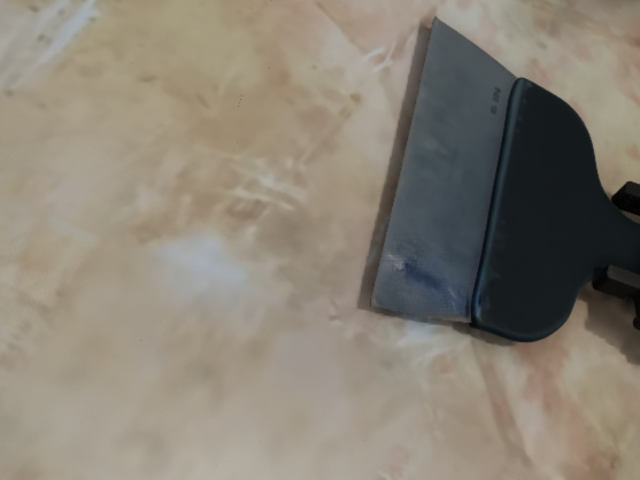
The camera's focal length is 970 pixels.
- estimated depth of the black scraper near column 511, row 196 (inches): 19.3
- pixel column 362, row 179 z-depth (inches): 18.3
- pixel column 15, row 418 distance from viewpoint (inches): 14.0
- which nearer pixel column 229, row 16 or pixel column 7, row 202: pixel column 7, row 202
- relative depth pixel column 518, row 292 wrt pixel column 260, row 425 (inches): 2.8
- estimated depth of pixel column 624, row 380 (inches): 20.1
- real distance pixel column 15, row 418 to pixel column 518, row 292 (inches): 9.6
